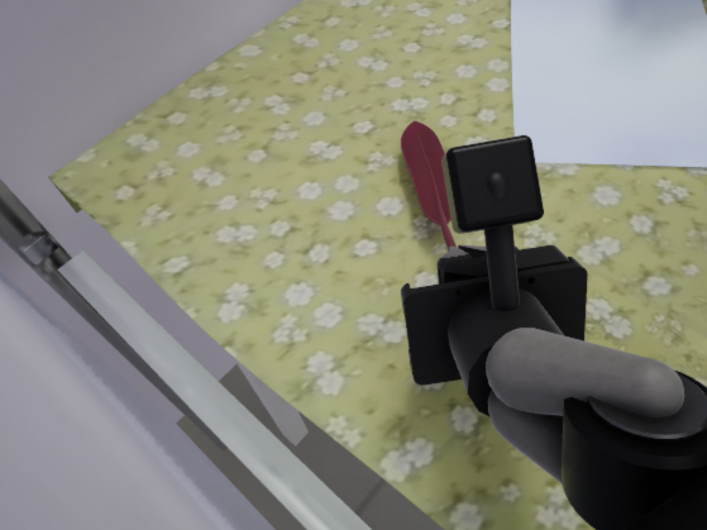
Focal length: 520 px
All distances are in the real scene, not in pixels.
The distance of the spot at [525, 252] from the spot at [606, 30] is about 41 cm.
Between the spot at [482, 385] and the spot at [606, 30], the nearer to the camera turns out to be the spot at [482, 385].
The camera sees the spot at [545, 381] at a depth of 22 cm.
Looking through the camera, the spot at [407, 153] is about 47 cm away.
